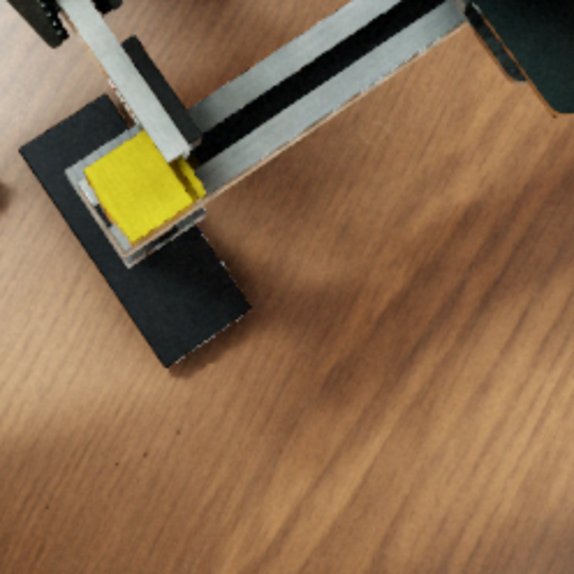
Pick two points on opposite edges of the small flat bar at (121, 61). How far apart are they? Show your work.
Actual span ~ 1.4 cm
Edges: (101, 75), (143, 47)
Span in the image = sqrt((143 - 101)**2 + (75 - 47)**2) = 50 px
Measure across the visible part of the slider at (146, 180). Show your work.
Actual span ~ 2.5 cm
Edges: (122, 143), (173, 220)
Span in the image = sqrt((173 - 122)**2 + (220 - 143)**2) = 92 px
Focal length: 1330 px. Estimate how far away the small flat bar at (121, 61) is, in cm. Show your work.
Distance from the camera = focal length * actual span / span in the image = 1330 * 1.4 / 50 = 37.2 cm
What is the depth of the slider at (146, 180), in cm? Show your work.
Distance from the camera = focal length * actual span / span in the image = 1330 * 2.5 / 92 = 36.1 cm
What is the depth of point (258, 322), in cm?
51.4
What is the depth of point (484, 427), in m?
0.517
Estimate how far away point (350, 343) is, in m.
0.517
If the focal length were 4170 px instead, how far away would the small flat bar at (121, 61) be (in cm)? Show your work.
Distance from the camera = focal length * actual span / span in the image = 4170 * 1.4 / 50 = 116.8 cm
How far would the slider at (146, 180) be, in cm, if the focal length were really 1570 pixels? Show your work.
Distance from the camera = focal length * actual span / span in the image = 1570 * 2.5 / 92 = 42.7 cm
